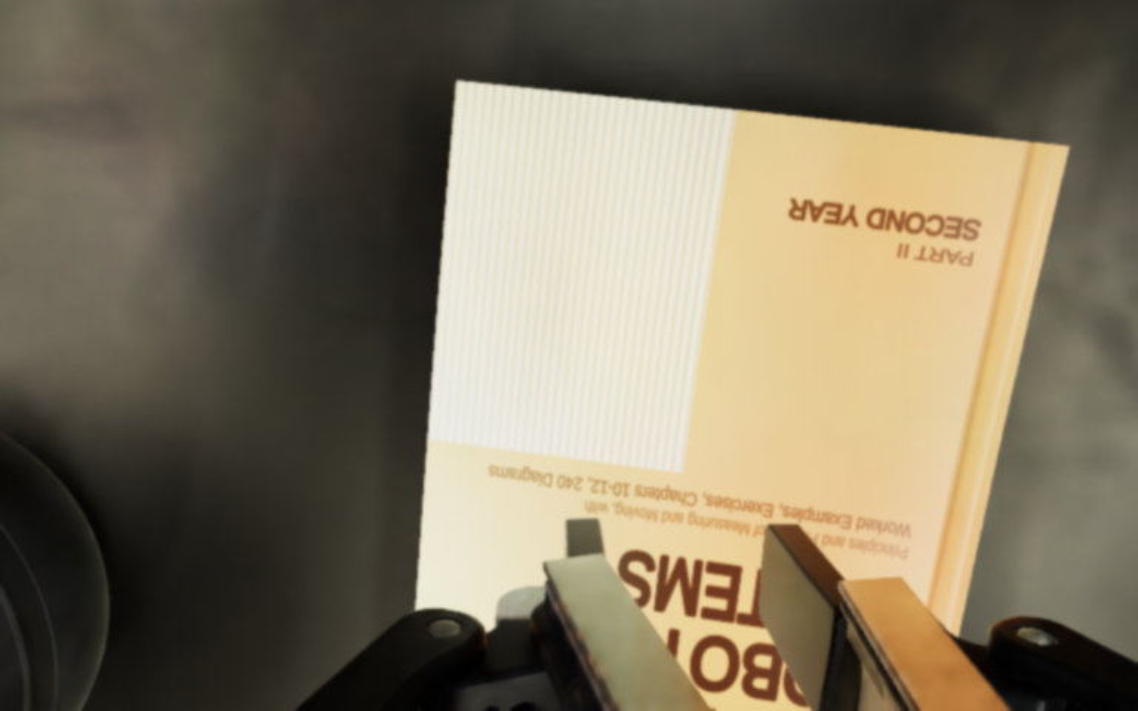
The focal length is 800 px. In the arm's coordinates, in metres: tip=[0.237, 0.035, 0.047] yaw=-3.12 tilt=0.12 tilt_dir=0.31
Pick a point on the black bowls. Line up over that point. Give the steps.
Black bowls: pixel (79, 602)
Going straight down, the gripper lands at: (663, 430)
Offset right in the picture ≈ -0.206 m
Offset up in the picture ≈ -0.075 m
Picture right, in the arm's axes = (cos(yaw), sin(yaw)) = (cos(-3.12), sin(-3.12)) = (-1.000, -0.022)
Picture up, in the arm's axes = (-sin(yaw), cos(yaw)) = (0.022, -1.000)
Move = offset right · picture right + offset up · picture up = -0.206 · (-1.000, -0.022) + (-0.075) · (0.022, -1.000) = (0.204, 0.080) m
New position = tip + move = (0.237, 0.035) + (0.204, 0.080) = (0.441, 0.115) m
Length of the move = √(0.204² + 0.080²) = 0.219 m
Lined up already (within 0.02 m)? 0.219 ≥ 0.02, so no
